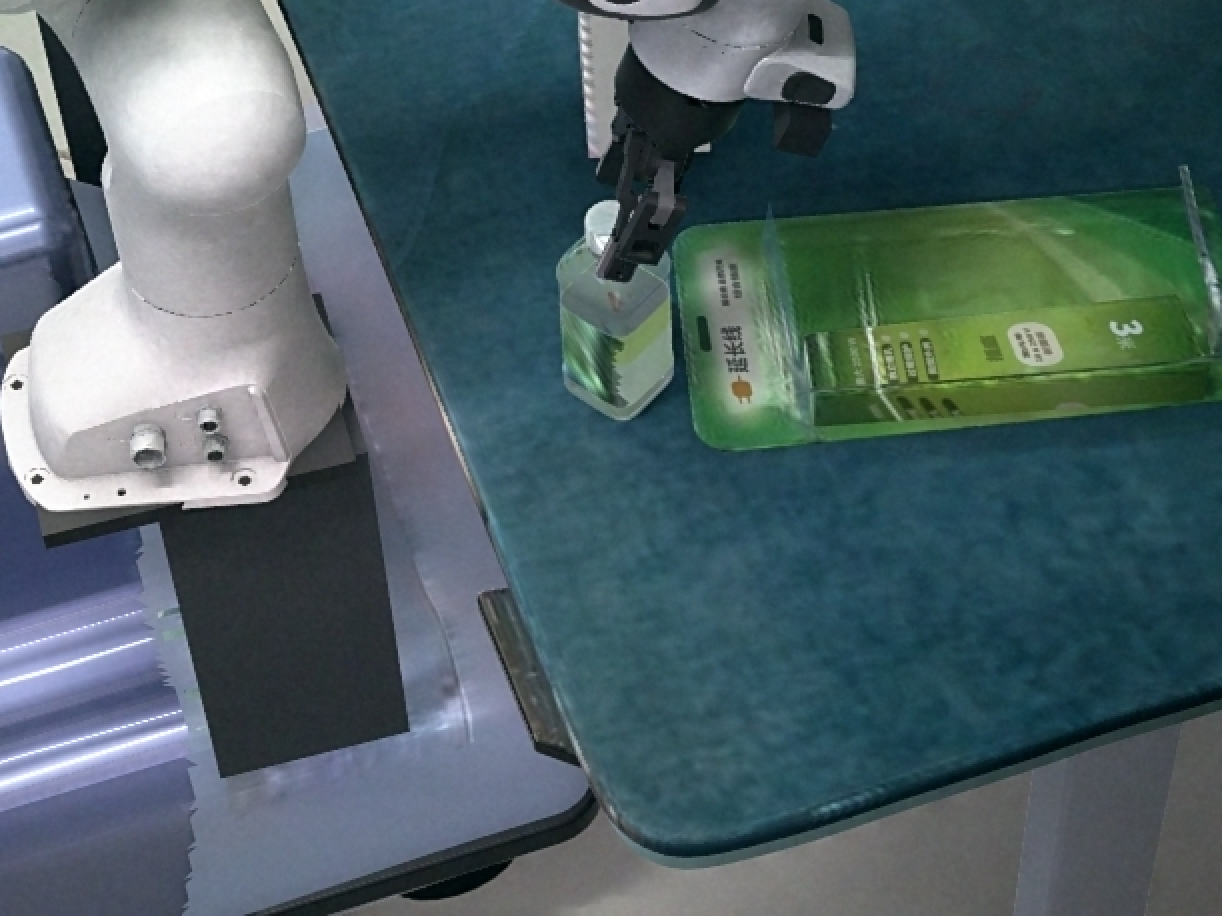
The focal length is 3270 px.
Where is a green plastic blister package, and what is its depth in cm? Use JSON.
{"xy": [821, 279], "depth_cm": 210.3}
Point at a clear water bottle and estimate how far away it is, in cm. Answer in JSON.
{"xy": [633, 373], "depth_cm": 205.6}
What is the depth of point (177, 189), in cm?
178.5
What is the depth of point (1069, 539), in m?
2.017
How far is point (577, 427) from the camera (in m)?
2.095
